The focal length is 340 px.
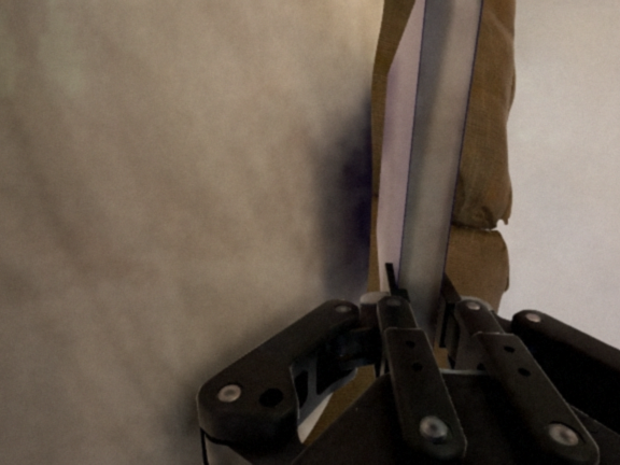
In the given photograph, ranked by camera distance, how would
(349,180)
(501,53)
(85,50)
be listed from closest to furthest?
(85,50) < (349,180) < (501,53)

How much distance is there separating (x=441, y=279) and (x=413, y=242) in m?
0.019

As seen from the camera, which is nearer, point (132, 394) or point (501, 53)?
point (132, 394)

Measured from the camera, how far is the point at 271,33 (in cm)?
11.4

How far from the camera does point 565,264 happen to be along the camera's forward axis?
2.451 ft

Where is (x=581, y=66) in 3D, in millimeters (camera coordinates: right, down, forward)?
(683, -418, 793)

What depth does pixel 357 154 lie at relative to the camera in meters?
0.191

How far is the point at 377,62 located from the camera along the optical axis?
0.475 metres

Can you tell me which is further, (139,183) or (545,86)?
(545,86)

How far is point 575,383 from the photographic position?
10.2cm

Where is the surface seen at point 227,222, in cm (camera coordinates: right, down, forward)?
(-2.2, -0.3, 9.8)

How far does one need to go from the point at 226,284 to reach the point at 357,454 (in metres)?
0.054

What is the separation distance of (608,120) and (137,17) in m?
1.055

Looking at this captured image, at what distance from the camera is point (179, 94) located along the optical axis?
0.270 feet

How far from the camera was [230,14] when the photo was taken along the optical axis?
0.096 metres

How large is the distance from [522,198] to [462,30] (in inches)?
32.66

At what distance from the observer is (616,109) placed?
30.01 inches

